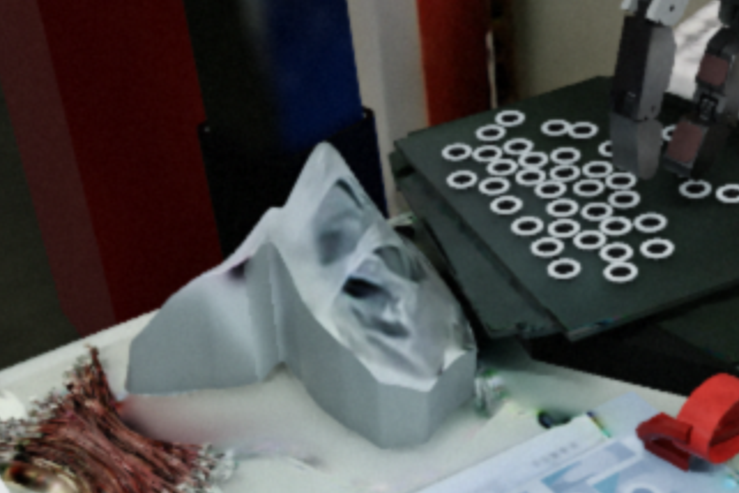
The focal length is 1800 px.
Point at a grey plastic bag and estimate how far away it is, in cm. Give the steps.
Position in the image: (311, 291)
Endpoints: (224, 262), (411, 444)
Span in pixels = √((411 − 224)² + (444 − 262)²) = 261 px
Physical span ≈ 20.8 cm
Distance from the camera = focal length × physical span / span in pixels = 1800 × 20.8 / 261 = 143.4 cm
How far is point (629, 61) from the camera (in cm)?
141.0
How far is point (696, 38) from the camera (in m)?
1.695
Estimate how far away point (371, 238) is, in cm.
144.2
